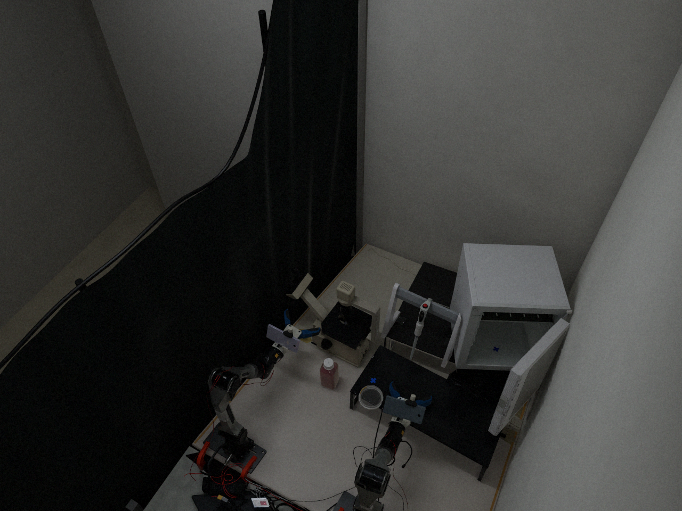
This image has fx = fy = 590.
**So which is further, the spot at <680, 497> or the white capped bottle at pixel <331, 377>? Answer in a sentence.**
Given the spot at <680, 497> and the white capped bottle at pixel <331, 377>, the farther one from the lens is the white capped bottle at pixel <331, 377>.

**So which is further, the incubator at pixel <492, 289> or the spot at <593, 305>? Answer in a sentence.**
Given the incubator at pixel <492, 289> and the spot at <593, 305>, the farther one from the lens is the incubator at pixel <492, 289>.

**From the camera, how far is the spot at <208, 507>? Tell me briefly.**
The camera is separated from the spot at <208, 507> by 220cm.

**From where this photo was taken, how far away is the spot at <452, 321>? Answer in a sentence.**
The spot at <452, 321> has a depth from the camera of 221cm.

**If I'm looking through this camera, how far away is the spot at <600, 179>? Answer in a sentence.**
As far as I can tell, the spot at <600, 179> is 204cm from the camera.

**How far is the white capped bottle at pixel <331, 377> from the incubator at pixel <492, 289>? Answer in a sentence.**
The white capped bottle at pixel <331, 377> and the incubator at pixel <492, 289> sit about 73cm from each other.

